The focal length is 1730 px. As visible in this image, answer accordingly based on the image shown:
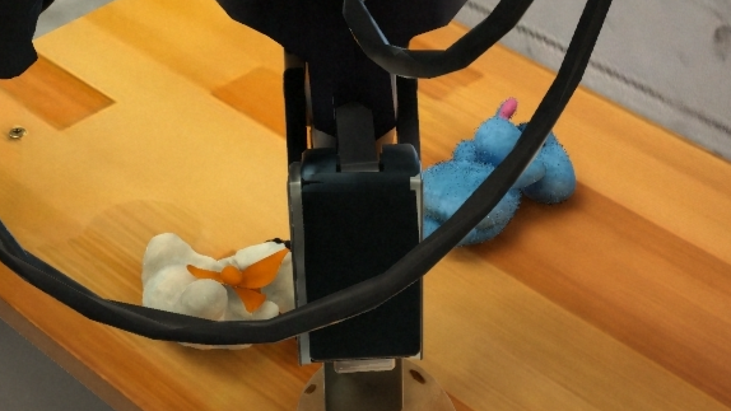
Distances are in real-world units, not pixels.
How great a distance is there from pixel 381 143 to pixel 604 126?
0.934 feet

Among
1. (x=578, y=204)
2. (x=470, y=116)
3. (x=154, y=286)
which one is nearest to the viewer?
(x=154, y=286)

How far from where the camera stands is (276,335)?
0.985 feet

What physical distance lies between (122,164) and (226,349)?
0.12m

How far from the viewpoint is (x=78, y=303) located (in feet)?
1.02

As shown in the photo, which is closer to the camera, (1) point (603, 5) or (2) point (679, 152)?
(1) point (603, 5)

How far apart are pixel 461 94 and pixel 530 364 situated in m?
0.17

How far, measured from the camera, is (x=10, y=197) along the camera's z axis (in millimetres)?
677

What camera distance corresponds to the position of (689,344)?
0.60 meters

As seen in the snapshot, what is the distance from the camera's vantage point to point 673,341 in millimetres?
603

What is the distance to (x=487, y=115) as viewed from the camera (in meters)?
0.71

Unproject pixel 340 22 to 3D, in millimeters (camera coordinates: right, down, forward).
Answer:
(-6, -44, 415)

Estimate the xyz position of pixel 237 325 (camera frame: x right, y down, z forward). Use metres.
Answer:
(-0.022, 0.021, 0.302)

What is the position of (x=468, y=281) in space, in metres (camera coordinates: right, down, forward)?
(0.037, 0.028, 0.630)

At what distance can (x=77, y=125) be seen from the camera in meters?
0.71

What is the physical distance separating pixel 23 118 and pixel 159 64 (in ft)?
0.22

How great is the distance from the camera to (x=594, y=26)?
28.8 centimetres

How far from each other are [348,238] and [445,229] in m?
0.12

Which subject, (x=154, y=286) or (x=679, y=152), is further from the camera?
(x=679, y=152)

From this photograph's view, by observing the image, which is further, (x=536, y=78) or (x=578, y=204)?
(x=536, y=78)

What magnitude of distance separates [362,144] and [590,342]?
21.2 centimetres

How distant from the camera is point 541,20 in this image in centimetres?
72.8

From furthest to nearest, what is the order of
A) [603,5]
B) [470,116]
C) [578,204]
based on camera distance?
[470,116] > [578,204] > [603,5]
